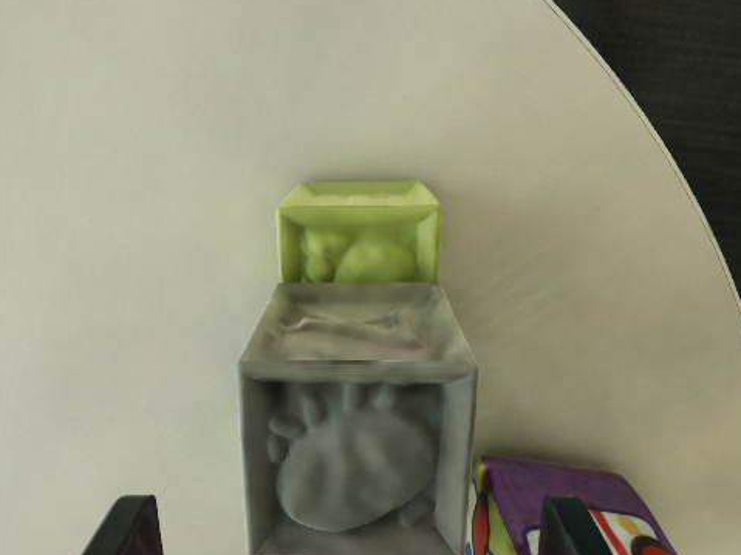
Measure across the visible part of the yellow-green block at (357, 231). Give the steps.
Real size ≈ 5.3 cm
Endpoints: (277, 231), (440, 231)
Apparent size = 440 − 277 = 163 px
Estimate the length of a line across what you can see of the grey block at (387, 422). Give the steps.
Real size ≈ 5.4 cm
Endpoints: (238, 422), (474, 422)
Apparent size = 474 − 238 = 236 px
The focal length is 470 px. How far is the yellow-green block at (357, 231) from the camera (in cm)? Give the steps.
Depth = focal length × real size ÷ apparent size = 470 × 5.3 ÷ 163 = 15.3 cm
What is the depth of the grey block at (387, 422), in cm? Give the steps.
Depth = focal length × real size ÷ apparent size = 470 × 5.4 ÷ 236 = 10.8 cm
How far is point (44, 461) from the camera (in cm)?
24.0
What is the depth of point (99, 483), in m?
0.244
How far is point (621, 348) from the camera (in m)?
0.226
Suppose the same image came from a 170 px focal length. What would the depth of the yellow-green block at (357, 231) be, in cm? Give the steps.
Depth = focal length × real size ÷ apparent size = 170 × 5.3 ÷ 163 = 5.5 cm
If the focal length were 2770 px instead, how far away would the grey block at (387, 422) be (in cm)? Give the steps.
Depth = focal length × real size ÷ apparent size = 2770 × 5.4 ÷ 236 = 63.4 cm
